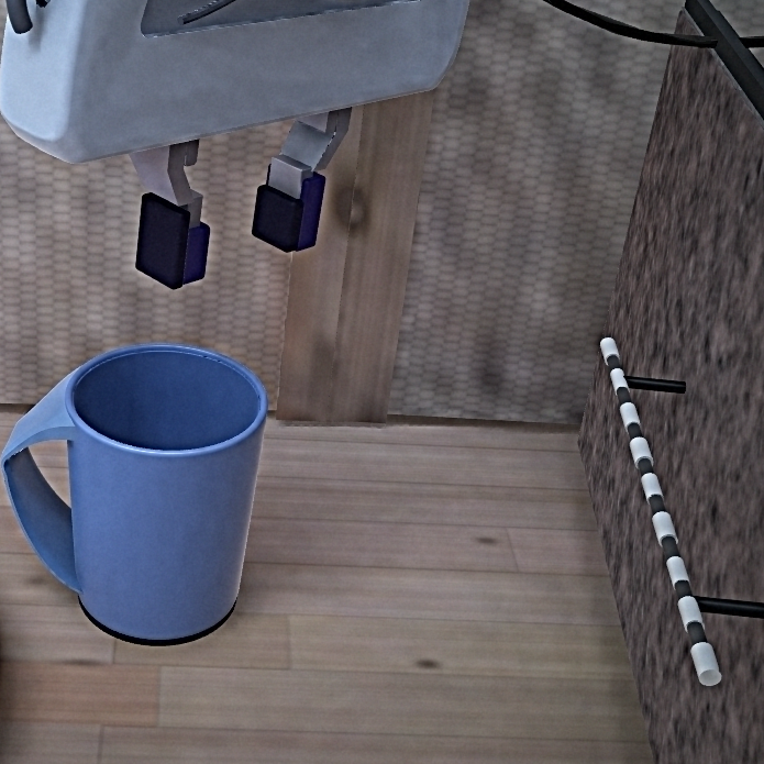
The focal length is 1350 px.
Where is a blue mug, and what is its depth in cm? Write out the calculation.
Location: (167, 511)
Edge pixels: (102, 630), (148, 344)
Size in the image = sqrt((148 - 102)^2 + (630 - 344)^2) = 290 px
Physical size ≈ 12.0 cm
Distance from the camera = focal length * physical size / size in the image = 1350 * 12.0 / 290 = 55.9 cm
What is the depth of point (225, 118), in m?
0.459
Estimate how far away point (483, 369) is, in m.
0.691
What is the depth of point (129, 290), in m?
0.657
